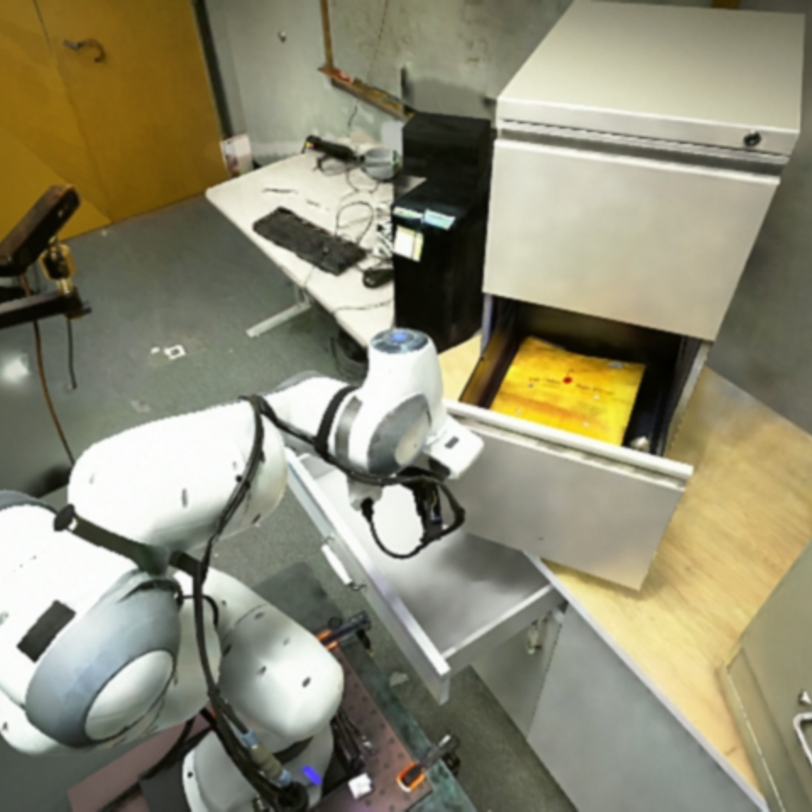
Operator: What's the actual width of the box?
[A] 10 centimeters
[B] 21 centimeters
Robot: B
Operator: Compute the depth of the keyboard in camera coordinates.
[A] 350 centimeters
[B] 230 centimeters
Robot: B
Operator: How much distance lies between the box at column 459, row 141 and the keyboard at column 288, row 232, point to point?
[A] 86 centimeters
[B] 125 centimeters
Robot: A
